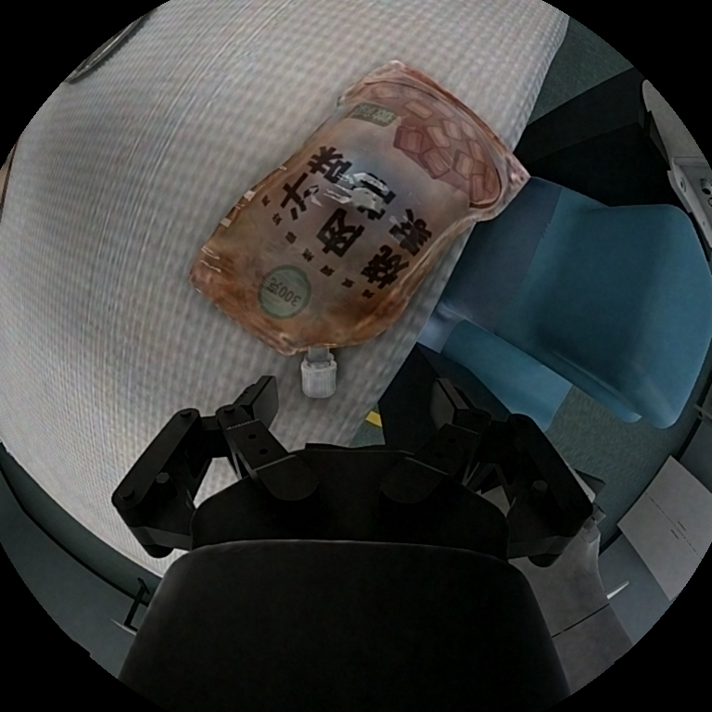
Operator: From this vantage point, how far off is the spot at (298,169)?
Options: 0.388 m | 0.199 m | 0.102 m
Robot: 0.102 m
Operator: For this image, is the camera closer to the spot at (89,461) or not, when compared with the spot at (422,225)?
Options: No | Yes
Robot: No
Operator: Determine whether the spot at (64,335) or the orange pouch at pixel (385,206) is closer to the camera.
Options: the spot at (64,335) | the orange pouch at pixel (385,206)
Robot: the orange pouch at pixel (385,206)
